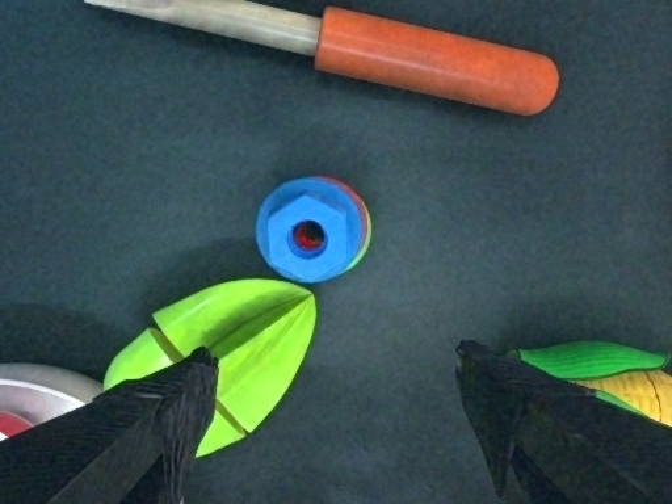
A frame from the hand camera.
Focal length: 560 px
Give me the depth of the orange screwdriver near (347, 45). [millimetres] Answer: 173 millimetres
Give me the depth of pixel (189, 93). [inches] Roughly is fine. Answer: 8 inches
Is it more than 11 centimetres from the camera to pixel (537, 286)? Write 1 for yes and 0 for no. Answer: 1
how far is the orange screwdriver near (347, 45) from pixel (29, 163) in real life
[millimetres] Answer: 122 millimetres
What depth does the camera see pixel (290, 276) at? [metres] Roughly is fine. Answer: 0.18 metres
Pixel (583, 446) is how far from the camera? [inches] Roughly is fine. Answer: 3 inches
